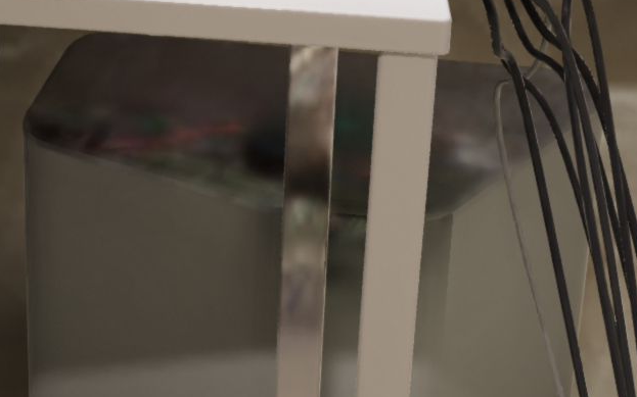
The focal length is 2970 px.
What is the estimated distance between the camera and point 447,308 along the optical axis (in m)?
2.01

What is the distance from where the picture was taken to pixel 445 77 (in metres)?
2.08

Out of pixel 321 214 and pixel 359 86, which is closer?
pixel 321 214

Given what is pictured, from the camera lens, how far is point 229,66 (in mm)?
2079

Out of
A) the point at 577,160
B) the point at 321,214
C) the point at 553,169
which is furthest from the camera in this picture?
the point at 553,169

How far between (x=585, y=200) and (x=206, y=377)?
0.41 metres

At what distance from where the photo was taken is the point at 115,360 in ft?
6.87

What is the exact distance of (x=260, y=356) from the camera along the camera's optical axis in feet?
6.67

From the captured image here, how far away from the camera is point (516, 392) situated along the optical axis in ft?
7.05

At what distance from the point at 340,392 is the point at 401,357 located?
16.85 inches

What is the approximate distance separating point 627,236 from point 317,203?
0.27m

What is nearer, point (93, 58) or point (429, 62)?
point (429, 62)

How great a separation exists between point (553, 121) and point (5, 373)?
25.22 inches

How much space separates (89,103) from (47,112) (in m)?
0.03

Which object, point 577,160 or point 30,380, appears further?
point 30,380

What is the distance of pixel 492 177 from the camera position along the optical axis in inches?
78.29

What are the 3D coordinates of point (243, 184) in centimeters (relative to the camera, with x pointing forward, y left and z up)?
(196.9, 5.0, 0.9)

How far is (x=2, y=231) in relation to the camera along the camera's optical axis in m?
2.42

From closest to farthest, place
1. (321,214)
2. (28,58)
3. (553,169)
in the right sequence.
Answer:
(321,214)
(553,169)
(28,58)

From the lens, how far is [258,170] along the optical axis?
198.2 centimetres

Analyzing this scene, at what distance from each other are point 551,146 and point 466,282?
0.11m

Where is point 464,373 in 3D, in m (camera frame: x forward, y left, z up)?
(2.071, -0.102, -0.122)

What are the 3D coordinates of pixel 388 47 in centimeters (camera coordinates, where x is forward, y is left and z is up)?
(149.5, -3.5, 7.6)
